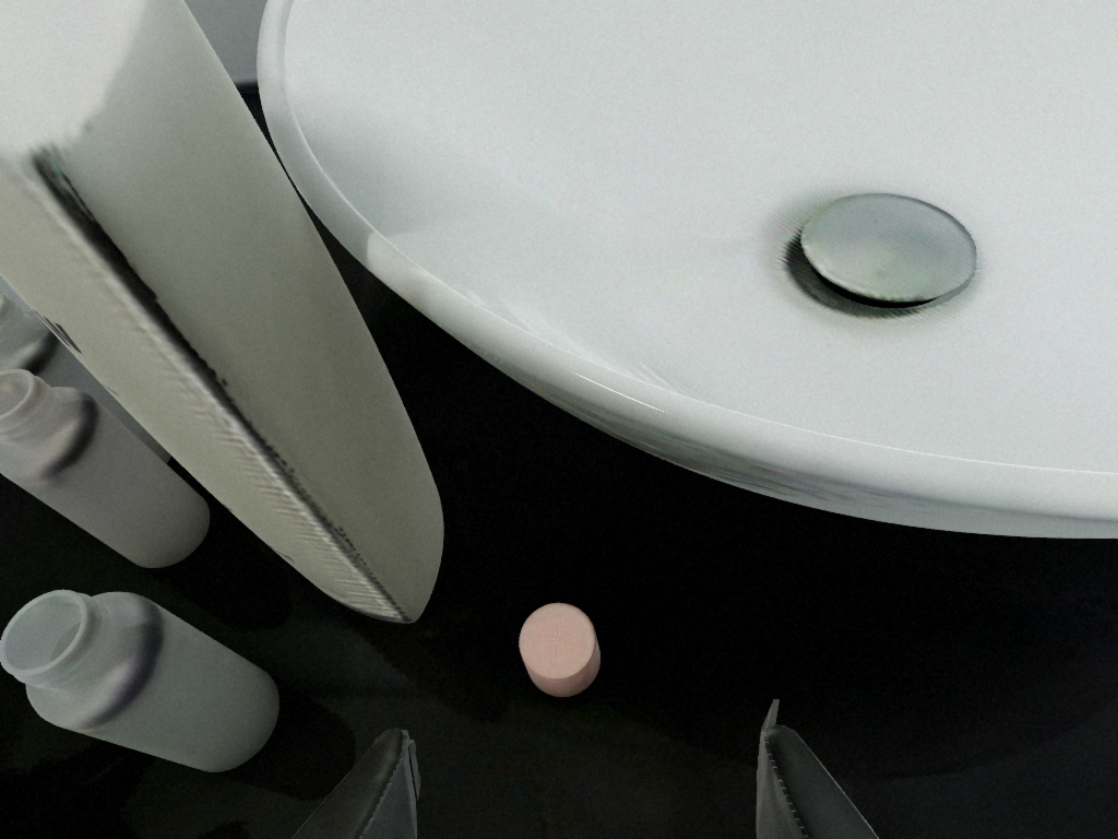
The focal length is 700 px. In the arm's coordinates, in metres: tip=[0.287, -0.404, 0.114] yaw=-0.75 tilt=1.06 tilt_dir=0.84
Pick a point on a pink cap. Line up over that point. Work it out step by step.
Pink cap: at (555, 656)
Spot straight below the gripper: (615, 834)
Error right in the picture ≈ -0.016 m
Error up in the picture ≈ 0.044 m
Picture right, in the arm's axes = (cos(yaw), sin(yaw)) = (cos(-0.75), sin(-0.75)) = (0.732, -0.682)
Picture up, in the arm's axes = (-sin(yaw), cos(yaw)) = (0.682, 0.732)
Move = error right · picture right + error up · picture up = -0.016 · (0.732, -0.682) + 0.044 · (0.682, 0.732) = (0.018, 0.043) m
Goal = tip + move = (0.287, -0.404) + (0.018, 0.043) = (0.305, -0.361) m
Distance to move = √(0.018² + 0.043²) = 0.047 m
Lined up before the move (within 0.02 m)? 0.047 ≥ 0.02, so no
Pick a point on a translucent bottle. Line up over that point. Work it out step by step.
Translucent bottle: at (102, 689)
Spot straight below the gripper: (615, 834)
Error right in the picture ≈ -0.115 m
Error up in the picture ≈ 0.020 m
Picture right, in the arm's axes = (cos(yaw), sin(yaw)) = (cos(-0.75), sin(-0.75)) = (0.732, -0.682)
Picture up, in the arm's axes = (-sin(yaw), cos(yaw)) = (0.682, 0.732)
Move = error right · picture right + error up · picture up = -0.115 · (0.732, -0.682) + 0.020 · (0.682, 0.732) = (-0.071, 0.093) m
Goal = tip + move = (0.287, -0.404) + (-0.071, 0.093) = (0.216, -0.311) m
Distance to move = √((-0.071)² + 0.093²) = 0.117 m
Lined up before the move (within 0.02 m)? 0.117 ≥ 0.02, so no
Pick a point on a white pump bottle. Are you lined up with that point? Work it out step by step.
White pump bottle: at (165, 310)
Spot straight below the gripper: (615, 834)
Error right in the picture ≈ -0.069 m
Error up in the picture ≈ 0.063 m
Picture right, in the arm's axes = (cos(yaw), sin(yaw)) = (cos(-0.75), sin(-0.75)) = (0.732, -0.682)
Picture up, in the arm's axes = (-sin(yaw), cos(yaw)) = (0.682, 0.732)
Move = error right · picture right + error up · picture up = -0.069 · (0.732, -0.682) + 0.063 · (0.682, 0.732) = (-0.008, 0.093) m
Goal = tip + move = (0.287, -0.404) + (-0.008, 0.093) = (0.279, -0.311) m
Distance to move = √((-0.008)² + 0.093²) = 0.093 m
Lined up (within 0.02 m)? 0.093 ≥ 0.02, so no
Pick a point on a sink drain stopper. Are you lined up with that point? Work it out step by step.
Sink drain stopper: at (880, 239)
Spot straight below the gripper: (615, 834)
Error right in the picture ≈ 0.111 m
Error up in the picture ≈ 0.208 m
Picture right, in the arm's axes = (cos(yaw), sin(yaw)) = (cos(-0.75), sin(-0.75)) = (0.732, -0.682)
Picture up, in the arm's axes = (-sin(yaw), cos(yaw)) = (0.682, 0.732)
Move = error right · picture right + error up · picture up = 0.111 · (0.732, -0.682) + 0.208 · (0.682, 0.732) = (0.223, 0.077) m
Goal = tip + move = (0.287, -0.404) + (0.223, 0.077) = (0.510, -0.327) m
Distance to move = √(0.223² + 0.077²) = 0.236 m
Lined up (within 0.02 m)? 0.236 ≥ 0.02, so no
